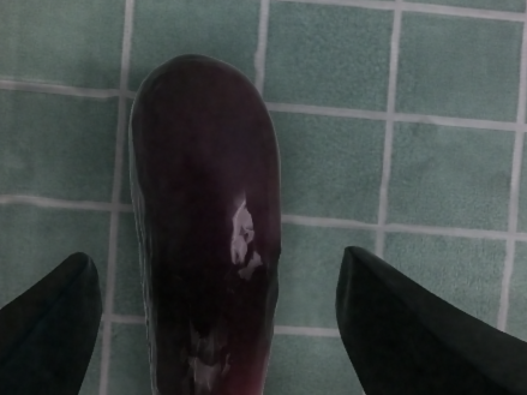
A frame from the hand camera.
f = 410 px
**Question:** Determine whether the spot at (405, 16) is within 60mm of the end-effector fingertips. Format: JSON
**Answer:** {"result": false}

